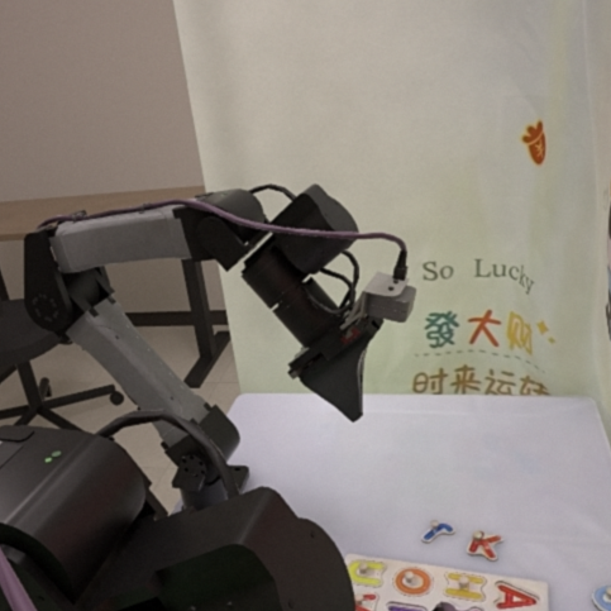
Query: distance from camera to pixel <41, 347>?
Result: 2.239 metres.
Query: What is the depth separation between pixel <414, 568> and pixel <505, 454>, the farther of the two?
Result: 0.196 metres.
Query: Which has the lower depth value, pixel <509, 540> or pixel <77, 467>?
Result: Pixel <77, 467>.
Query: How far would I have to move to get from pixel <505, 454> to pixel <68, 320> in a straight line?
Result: 0.632 metres.
